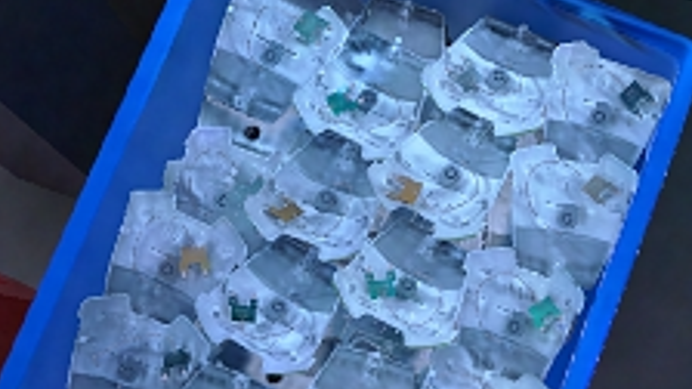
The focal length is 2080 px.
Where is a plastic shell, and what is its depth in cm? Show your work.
Pixel: (449, 81)
Endpoints: (445, 51), (549, 97)
Size in the image = sqrt((549 - 445)**2 + (97 - 51)**2) = 114 px
Actual size ~ 9.2 cm
Distance = focal length * actual size / size in the image = 2080 * 9.2 / 114 = 167.9 cm
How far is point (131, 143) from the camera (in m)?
1.593
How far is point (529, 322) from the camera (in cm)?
164.4
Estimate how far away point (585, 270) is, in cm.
166.0
